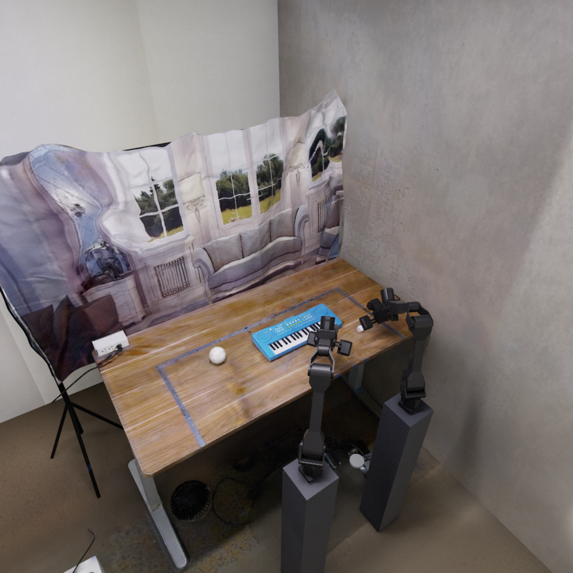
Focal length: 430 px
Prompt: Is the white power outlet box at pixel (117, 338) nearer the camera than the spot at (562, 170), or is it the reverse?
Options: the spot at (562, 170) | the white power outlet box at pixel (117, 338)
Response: the spot at (562, 170)

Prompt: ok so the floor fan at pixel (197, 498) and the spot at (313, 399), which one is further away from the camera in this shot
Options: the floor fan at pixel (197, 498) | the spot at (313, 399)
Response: the floor fan at pixel (197, 498)

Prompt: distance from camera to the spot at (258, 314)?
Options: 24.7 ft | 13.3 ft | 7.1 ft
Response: 7.1 ft

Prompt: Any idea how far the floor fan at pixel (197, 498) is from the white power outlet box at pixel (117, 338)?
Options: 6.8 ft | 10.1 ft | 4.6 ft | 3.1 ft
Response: 3.1 ft

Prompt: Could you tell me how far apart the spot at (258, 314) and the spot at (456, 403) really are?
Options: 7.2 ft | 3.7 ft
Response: 3.7 ft

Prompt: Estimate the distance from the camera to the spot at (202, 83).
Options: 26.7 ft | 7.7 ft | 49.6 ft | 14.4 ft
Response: 7.7 ft

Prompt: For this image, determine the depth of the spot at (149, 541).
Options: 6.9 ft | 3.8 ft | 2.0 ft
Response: 6.9 ft

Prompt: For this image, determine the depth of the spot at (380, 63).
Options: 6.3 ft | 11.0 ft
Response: 6.3 ft

